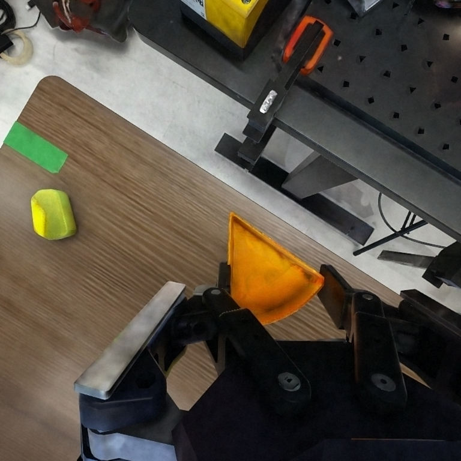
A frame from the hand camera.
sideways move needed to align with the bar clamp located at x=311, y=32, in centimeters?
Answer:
right: 3.5 centimeters
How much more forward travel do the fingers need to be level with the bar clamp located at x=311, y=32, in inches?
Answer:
approximately 3.4 inches
